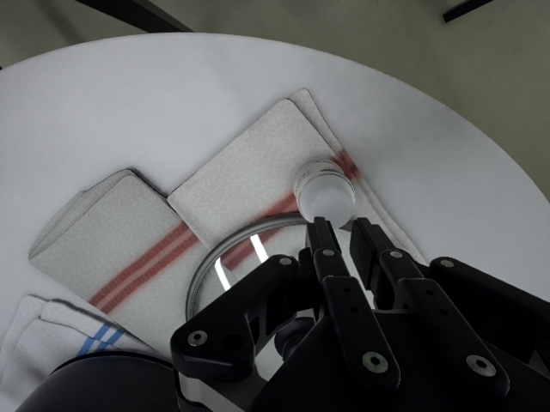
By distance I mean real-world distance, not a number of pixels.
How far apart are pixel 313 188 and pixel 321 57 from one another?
0.110m

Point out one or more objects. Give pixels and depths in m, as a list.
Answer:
- red striped towel (127, 259): 0.296 m
- white container (309, 174): 0.223 m

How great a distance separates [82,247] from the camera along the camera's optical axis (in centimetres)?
29.2

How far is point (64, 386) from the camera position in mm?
295

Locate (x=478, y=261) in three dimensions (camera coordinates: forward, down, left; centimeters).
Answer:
(29.9, 5.6, -20.5)

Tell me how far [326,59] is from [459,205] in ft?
0.593

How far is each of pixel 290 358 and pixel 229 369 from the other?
0.054ft

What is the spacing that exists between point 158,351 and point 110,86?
0.926 feet

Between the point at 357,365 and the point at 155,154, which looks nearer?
the point at 357,365

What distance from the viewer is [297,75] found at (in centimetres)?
24.0

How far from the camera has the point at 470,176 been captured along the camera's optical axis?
0.877 ft

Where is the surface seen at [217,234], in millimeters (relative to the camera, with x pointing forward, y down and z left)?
(286, 28, 55)

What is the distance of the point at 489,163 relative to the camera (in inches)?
10.34

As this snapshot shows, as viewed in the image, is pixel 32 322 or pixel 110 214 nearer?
pixel 110 214

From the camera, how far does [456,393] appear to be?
7.0 centimetres

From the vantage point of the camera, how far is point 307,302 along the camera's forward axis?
0.122 m

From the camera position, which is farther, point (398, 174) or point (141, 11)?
point (141, 11)

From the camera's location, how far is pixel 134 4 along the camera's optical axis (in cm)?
46.2
